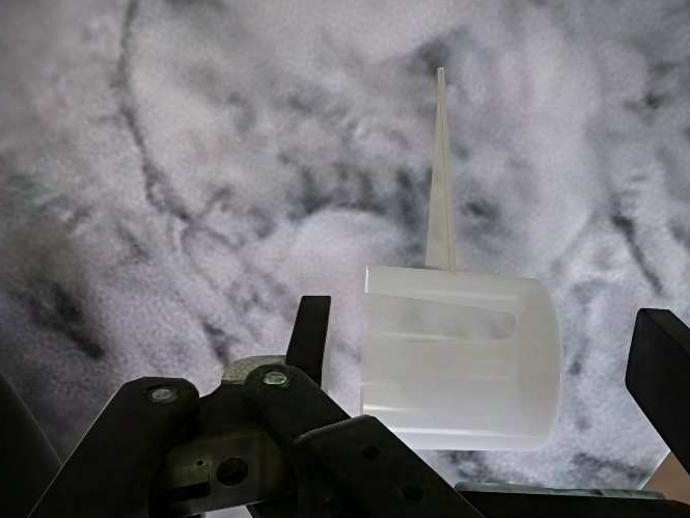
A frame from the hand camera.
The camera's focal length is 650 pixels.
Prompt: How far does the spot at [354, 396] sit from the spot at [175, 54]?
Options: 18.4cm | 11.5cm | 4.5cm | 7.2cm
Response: 11.5cm

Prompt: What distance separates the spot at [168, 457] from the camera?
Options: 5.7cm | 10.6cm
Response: 10.6cm

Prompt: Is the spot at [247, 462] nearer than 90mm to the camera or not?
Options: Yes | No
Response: No

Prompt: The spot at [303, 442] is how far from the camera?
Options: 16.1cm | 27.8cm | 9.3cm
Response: 9.3cm

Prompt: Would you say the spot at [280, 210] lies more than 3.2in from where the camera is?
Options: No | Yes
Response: Yes

